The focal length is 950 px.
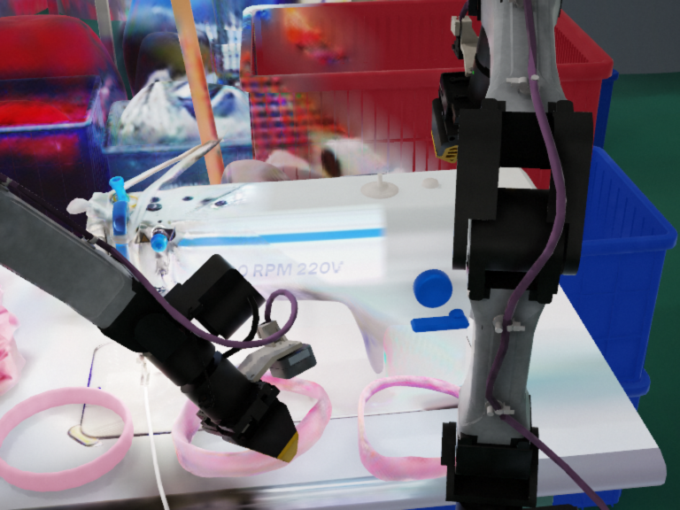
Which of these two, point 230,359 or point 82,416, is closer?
point 82,416

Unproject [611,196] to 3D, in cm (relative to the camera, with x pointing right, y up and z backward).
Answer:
(55.7, 12.1, -194.1)

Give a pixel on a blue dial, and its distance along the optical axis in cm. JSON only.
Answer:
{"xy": [436, 286], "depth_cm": 105.8}

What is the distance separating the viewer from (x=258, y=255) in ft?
3.427

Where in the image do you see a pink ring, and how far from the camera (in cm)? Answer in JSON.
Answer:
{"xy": [388, 467], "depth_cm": 100.4}

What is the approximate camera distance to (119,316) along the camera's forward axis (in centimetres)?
87.1

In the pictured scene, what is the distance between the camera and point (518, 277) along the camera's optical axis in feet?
2.344

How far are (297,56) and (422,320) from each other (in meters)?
0.887

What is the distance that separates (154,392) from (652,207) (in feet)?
3.440

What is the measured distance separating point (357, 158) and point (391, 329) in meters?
0.475

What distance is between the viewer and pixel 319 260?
3.450ft

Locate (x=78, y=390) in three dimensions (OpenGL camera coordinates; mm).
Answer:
(-312, -161, -1126)

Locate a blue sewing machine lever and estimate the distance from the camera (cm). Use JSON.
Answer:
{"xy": [455, 323], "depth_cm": 109.7}

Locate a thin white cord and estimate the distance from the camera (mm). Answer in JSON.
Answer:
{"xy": [155, 456], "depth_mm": 1048}

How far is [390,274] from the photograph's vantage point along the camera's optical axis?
1.070 meters

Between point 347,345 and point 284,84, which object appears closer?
point 347,345

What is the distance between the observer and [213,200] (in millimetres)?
1067

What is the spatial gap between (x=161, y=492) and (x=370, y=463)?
8.81 inches

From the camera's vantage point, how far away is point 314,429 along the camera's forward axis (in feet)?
3.467

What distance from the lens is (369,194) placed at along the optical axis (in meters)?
1.072

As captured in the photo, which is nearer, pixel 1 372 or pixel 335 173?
pixel 1 372
